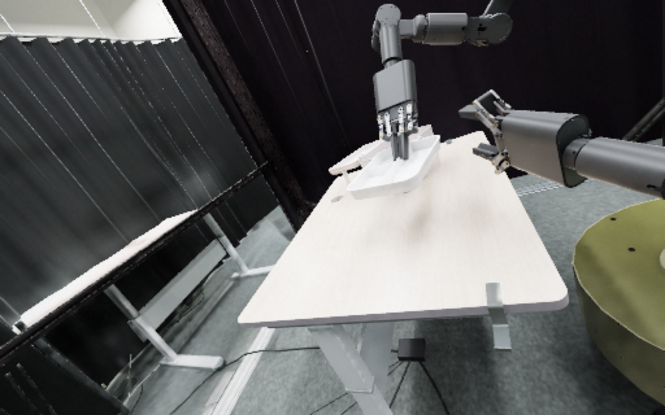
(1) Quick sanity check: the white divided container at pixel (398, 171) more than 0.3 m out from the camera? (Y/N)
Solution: Y
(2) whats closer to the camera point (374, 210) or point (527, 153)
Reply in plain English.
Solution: Between point (527, 153) and point (374, 210), the nearer to the camera turns out to be point (527, 153).
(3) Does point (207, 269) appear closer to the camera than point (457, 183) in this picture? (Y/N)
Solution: N
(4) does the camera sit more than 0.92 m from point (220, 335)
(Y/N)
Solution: Y
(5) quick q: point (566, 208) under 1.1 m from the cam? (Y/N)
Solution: N
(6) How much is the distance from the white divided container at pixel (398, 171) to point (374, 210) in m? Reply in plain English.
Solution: Between the white divided container at pixel (398, 171) and point (374, 210), the distance is 0.216 m.
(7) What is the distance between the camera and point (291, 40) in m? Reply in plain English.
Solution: From where the picture was taken, point (291, 40) is about 1.975 m away.
